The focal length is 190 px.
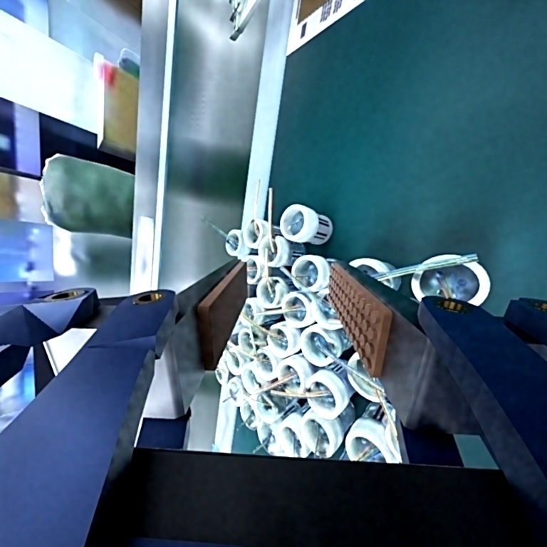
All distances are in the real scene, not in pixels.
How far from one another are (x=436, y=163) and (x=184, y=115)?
2.016 feet

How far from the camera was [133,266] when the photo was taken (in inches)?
35.19

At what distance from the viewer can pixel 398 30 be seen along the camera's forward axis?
0.18 metres

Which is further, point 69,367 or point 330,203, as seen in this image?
point 330,203

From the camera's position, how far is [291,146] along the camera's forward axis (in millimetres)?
262

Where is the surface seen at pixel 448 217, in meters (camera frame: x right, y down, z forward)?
(0.140, -0.045, 0.155)

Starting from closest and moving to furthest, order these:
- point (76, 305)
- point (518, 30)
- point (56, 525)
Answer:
1. point (56, 525)
2. point (76, 305)
3. point (518, 30)

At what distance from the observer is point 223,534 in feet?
0.04

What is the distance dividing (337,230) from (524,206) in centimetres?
13.1

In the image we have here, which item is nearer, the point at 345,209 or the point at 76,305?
the point at 76,305

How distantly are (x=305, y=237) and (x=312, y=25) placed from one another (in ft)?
0.90

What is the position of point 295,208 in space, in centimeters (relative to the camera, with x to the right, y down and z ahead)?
(2.2, -6.5, 19.3)

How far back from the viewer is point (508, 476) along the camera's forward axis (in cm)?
1.5

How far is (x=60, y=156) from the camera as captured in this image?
1106mm

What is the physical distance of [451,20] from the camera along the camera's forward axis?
0.15 metres

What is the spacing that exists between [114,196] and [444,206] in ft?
5.54

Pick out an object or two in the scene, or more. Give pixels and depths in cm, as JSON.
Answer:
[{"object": "flat cardboard carton", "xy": [309, 30], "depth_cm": 24.1}]

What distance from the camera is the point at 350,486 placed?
16 mm
